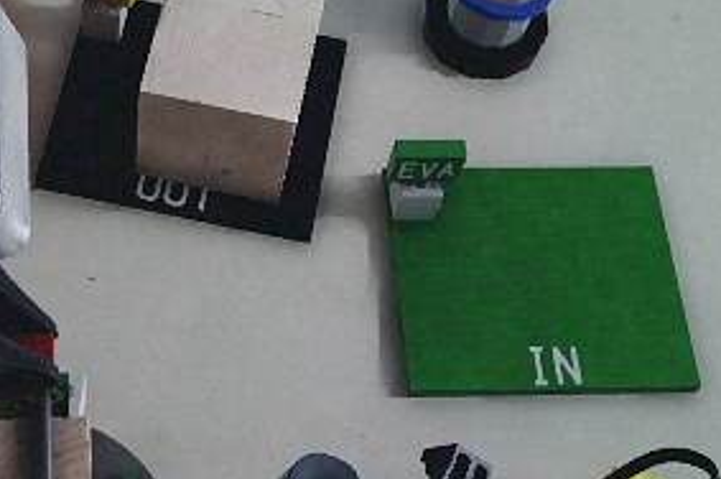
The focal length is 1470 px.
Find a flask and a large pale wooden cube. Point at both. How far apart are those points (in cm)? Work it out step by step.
Flask: pixel (472, 1), depth ≈ 80.0 cm
Large pale wooden cube: pixel (245, 49), depth ≈ 73.5 cm
Difference in the image plane ≈ 13.1 cm
Depth difference = 80.0 − 73.5 = 6.5 cm
Total distance = √(difference in the image plane² + depth difference²) = √(13.1² + 6.5²) = 14.6 cm
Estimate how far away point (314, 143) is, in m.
0.805
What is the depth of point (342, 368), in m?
0.752
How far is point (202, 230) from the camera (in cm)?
78.6
